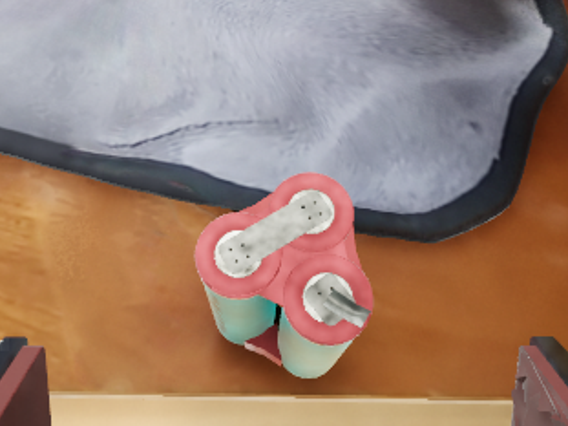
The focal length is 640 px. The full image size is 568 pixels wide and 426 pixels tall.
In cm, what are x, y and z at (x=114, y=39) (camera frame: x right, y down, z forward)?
(-6.3, -6.4, 22.7)

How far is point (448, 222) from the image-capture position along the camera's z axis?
20.8 centimetres

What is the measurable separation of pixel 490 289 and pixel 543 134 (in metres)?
0.061

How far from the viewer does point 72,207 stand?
0.211 meters

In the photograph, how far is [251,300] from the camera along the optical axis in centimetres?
14.2

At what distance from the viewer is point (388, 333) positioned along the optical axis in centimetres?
20.1

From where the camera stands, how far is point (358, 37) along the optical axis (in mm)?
231

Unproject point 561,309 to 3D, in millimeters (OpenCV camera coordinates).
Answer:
(86, 29, 206)

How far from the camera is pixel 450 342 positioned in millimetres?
201

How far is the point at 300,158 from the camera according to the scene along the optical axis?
0.214m

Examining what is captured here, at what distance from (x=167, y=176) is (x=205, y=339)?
5.3 cm

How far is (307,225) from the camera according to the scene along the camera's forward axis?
0.463ft

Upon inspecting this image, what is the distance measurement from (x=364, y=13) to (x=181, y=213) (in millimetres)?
102

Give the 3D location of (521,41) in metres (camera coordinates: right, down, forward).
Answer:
(0.088, -0.064, 0.233)

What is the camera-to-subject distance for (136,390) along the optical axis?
0.193m

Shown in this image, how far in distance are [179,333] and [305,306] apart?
7.5cm
